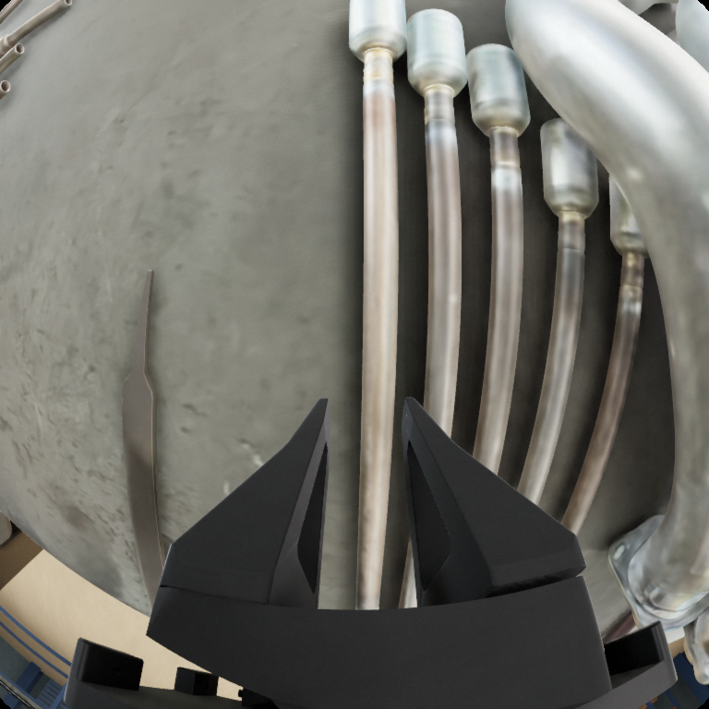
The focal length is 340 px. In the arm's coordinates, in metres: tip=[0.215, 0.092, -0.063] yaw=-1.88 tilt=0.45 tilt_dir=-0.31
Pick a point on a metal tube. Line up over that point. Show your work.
Metal tube: at (388, 20)
Spot straight below the gripper: (365, 398)
Gap right in the picture ≈ 0.010 m
Gap up in the picture ≈ 0.165 m
Picture right, in the arm's axes = (cos(yaw), sin(yaw)) = (cos(-1.88), sin(-1.88)) = (-0.304, -0.953)
Picture up, in the arm's axes = (-sin(yaw), cos(yaw)) = (0.953, -0.304)
Move = gap right × picture right + gap up × picture up = 0.010 × (-0.304, -0.953) + 0.165 × (0.953, -0.304) = (0.154, -0.060) m
Goal = tip + move = (0.215, 0.092) + (0.154, -0.060) = (0.369, 0.032) m
Length of the move = √(0.154² + (-0.060)²) = 0.165 m
Already lined up (within 0.02 m)? 0.165 ≥ 0.02, so no
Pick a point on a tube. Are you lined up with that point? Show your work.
Tube: at (440, 81)
Spot straight below the gripper: (365, 398)
Gap right in the picture ≈ 0.031 m
Gap up in the picture ≈ 0.133 m
Picture right, in the arm's axes = (cos(yaw), sin(yaw)) = (cos(-1.88), sin(-1.88)) = (-0.304, -0.953)
Picture up, in the arm's axes = (-sin(yaw), cos(yaw)) = (0.953, -0.304)
Move = gap right × picture right + gap up × picture up = 0.031 × (-0.304, -0.953) + 0.133 × (0.953, -0.304) = (0.117, -0.070) m
Goal = tip + move = (0.215, 0.092) + (0.117, -0.070) = (0.332, 0.022) m
Length of the move = √(0.117² + (-0.070)²) = 0.136 m
Lined up (within 0.02 m)? 0.136 ≥ 0.02, so no
